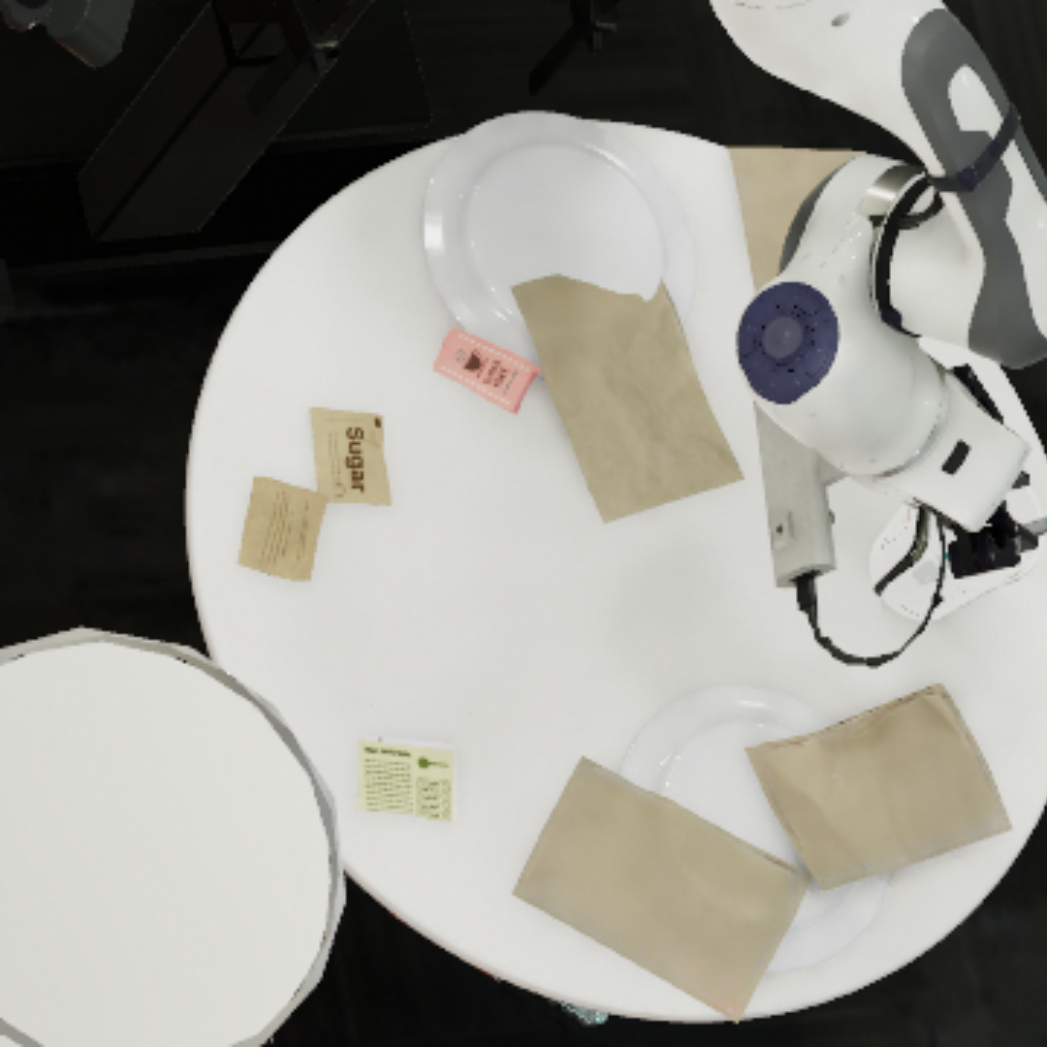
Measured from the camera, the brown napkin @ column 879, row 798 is 4.4 meters away.
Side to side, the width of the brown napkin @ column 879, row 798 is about 0.1 meters.
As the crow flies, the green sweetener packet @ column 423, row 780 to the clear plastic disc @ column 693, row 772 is 0.2 meters.
